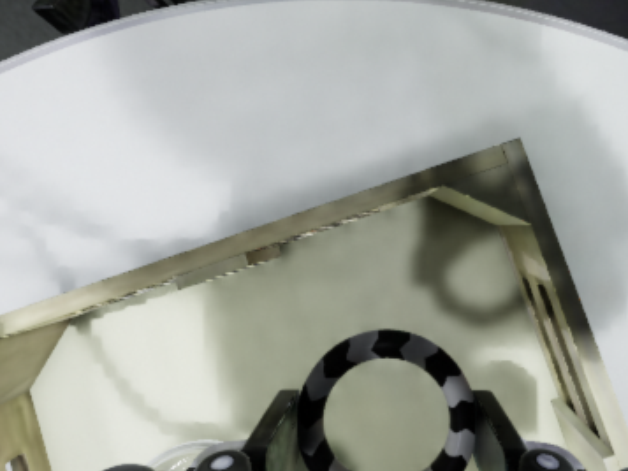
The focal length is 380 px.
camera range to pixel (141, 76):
9.1 inches
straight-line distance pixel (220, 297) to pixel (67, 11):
8.7 inches
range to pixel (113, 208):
9.3 inches
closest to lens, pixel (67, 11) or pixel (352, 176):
pixel (352, 176)
